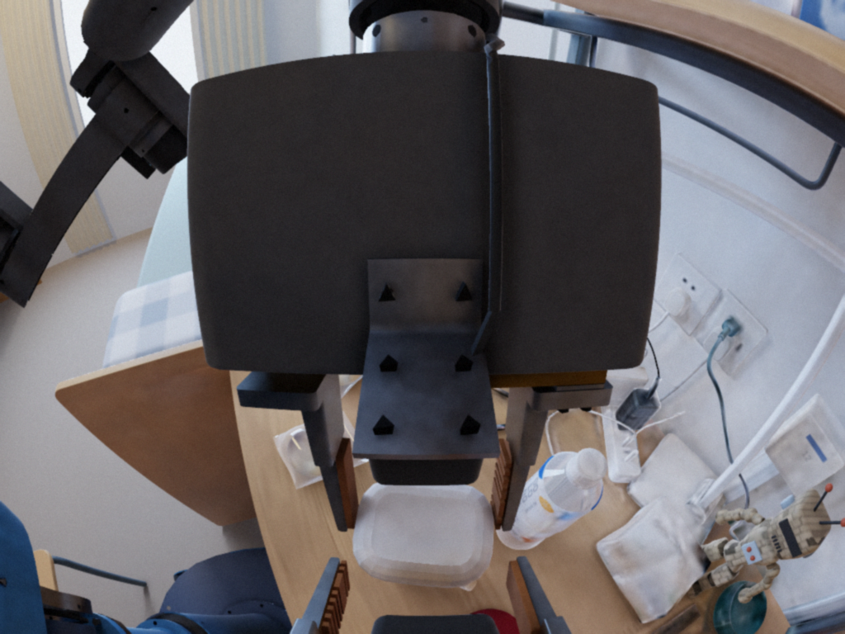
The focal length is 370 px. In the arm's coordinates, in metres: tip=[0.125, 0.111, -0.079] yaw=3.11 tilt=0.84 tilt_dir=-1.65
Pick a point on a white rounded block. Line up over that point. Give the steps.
White rounded block: pixel (417, 524)
Spot straight below the gripper: (427, 577)
Gap right in the image ≈ -0.005 m
Gap up in the image ≈ 0.021 m
Image right, in the arm's axes = (cos(yaw), sin(yaw)) = (cos(3.11), sin(3.11)) = (-1.000, 0.032)
Image up, in the arm's axes = (-sin(yaw), cos(yaw)) = (-0.032, -1.000)
Move = gap right × image right + gap up × image up = -0.005 × (-1.000, 0.032) + 0.021 × (-0.032, -1.000) = (0.004, -0.021) m
New position = tip + move = (0.125, 0.111) + (0.004, -0.021) = (0.129, 0.090) m
Length of the move = √(0.004² + (-0.021)²) = 0.021 m
Lined up before the move (within 0.02 m)? 0.021 ≥ 0.02, so no
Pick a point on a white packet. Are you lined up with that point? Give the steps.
White packet: pixel (643, 551)
Spot straight below the gripper: (427, 577)
Gap right in the image ≈ 0.259 m
Gap up in the image ≈ 0.016 m
Image right, in the arm's axes = (cos(yaw), sin(yaw)) = (cos(3.11), sin(3.11)) = (-1.000, 0.032)
Image up, in the arm's axes = (-sin(yaw), cos(yaw)) = (-0.032, -1.000)
Move = gap right × image right + gap up × image up = 0.259 × (-1.000, 0.032) + 0.016 × (-0.032, -1.000) = (-0.260, -0.008) m
New position = tip + move = (0.125, 0.111) + (-0.260, -0.008) = (-0.135, 0.103) m
Length of the move = √((-0.260)² + (-0.008)²) = 0.260 m
Lined up (within 0.02 m)? 0.260 ≥ 0.02, so no
